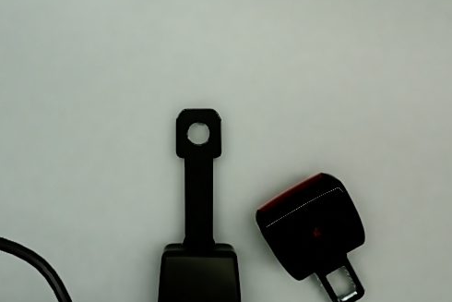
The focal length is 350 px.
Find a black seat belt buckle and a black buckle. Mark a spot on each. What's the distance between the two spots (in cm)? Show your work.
Black seat belt buckle: at (205, 283), depth ≈ 19.7 cm
Black buckle: at (298, 235), depth ≈ 19.0 cm
Gap in the image plane ≈ 5.8 cm
Depth gap = 19.7 − 19.0 = 0.7 cm
Total distance = √(gap in the image plane² + depth gap²) = √(5.8² + 0.7²) = 5.8 cm
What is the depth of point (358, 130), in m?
0.220
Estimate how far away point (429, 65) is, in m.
0.219
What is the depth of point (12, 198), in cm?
22.3
